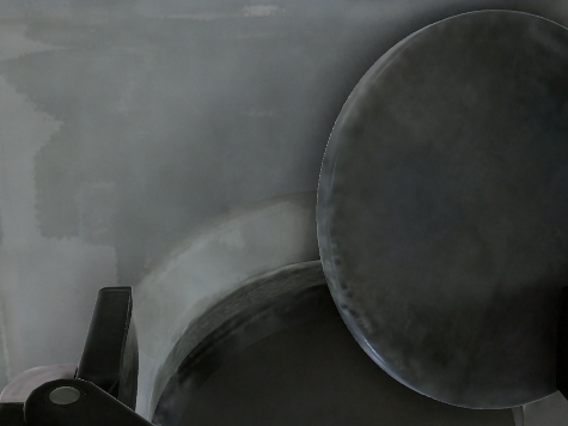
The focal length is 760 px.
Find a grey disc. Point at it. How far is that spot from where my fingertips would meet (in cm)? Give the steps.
Where the fingertips would meet: at (333, 300), depth ≈ 17.0 cm
Grey disc: at (496, 160), depth ≈ 15.0 cm
Forward = object depth - fingertip depth = 15.0 - 17.0 = -2.0 cm
Right of the fingertips ≈ 2.9 cm
Down from the fingertips ≈ -2.9 cm
Straight-line distance = sqrt(forward^2 + right^2 + down^2) = sqrt((-2.0)^2 + 2.9^2 + (-2.9)^2) = 4.6 cm
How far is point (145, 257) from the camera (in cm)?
17.3
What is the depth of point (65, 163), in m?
0.17
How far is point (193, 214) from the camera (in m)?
0.17
